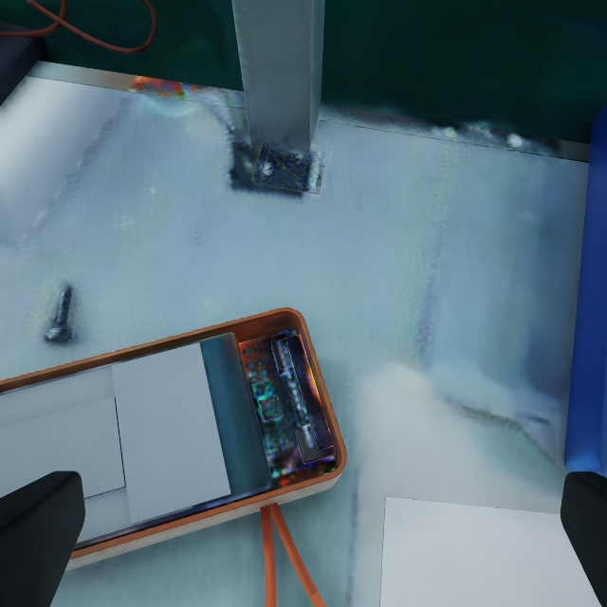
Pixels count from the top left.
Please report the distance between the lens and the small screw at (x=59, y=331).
About 0.226m.
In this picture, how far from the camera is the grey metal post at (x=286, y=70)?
About 0.235m.
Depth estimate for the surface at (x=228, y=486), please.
About 0.163m.
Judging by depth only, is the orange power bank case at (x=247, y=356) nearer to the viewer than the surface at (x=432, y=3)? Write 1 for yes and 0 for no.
1
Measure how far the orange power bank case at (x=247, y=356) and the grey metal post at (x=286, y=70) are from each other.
About 0.141m.
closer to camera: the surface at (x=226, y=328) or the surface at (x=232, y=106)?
The surface at (x=226, y=328).
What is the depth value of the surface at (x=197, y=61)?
About 0.325m.
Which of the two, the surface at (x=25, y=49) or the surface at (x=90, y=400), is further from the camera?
The surface at (x=25, y=49).
